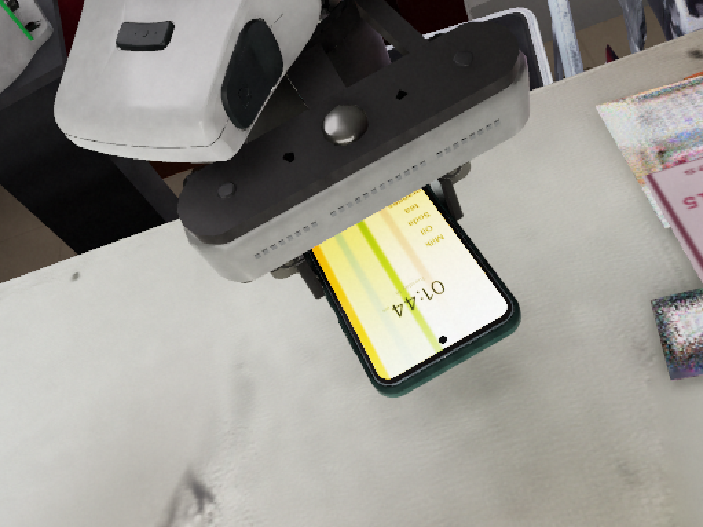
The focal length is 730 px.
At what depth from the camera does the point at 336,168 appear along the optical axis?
220mm

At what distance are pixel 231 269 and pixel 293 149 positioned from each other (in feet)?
0.15

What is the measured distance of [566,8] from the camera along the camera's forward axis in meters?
0.95

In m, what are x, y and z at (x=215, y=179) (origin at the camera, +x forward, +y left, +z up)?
(0.230, 0.044, 0.027)

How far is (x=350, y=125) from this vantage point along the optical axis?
0.22 m

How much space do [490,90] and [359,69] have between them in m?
0.07

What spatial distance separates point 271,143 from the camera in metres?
0.23

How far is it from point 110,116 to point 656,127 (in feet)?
1.24

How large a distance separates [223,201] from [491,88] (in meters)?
0.09

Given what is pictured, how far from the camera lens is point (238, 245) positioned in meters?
0.23

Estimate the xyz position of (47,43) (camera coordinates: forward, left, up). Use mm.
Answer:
(785, 341, 247)

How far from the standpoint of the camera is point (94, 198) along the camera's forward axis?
3.163 feet

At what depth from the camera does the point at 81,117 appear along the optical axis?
221 millimetres

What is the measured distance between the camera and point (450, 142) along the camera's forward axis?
0.23 m

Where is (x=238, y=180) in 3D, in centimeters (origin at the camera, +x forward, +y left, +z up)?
(22.7, 3.6, 2.7)

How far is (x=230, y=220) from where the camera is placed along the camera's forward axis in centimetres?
22.2

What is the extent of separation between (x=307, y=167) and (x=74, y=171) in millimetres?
783
